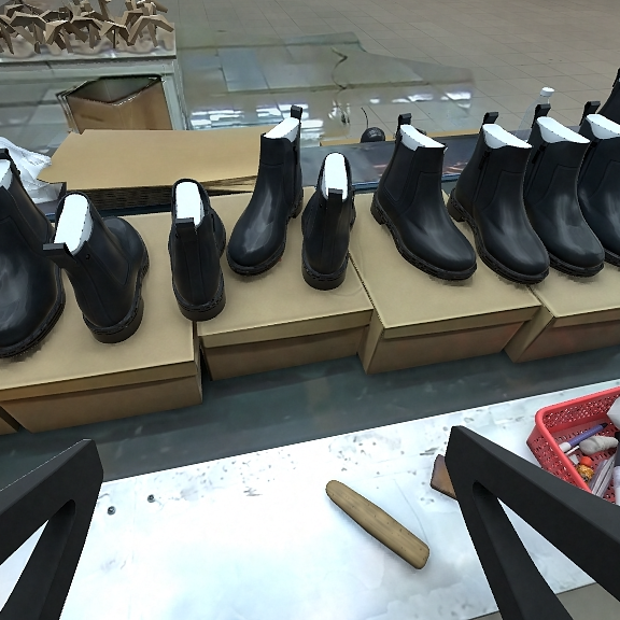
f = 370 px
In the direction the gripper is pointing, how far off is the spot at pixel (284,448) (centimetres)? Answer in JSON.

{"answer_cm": 31}

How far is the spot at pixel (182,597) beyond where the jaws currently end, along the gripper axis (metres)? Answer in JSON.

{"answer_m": 0.17}

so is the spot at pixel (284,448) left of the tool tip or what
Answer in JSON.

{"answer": false}

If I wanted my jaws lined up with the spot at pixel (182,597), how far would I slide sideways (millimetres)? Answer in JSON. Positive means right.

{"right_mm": -107}

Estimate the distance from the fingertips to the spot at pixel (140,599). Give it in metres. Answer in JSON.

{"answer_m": 0.45}

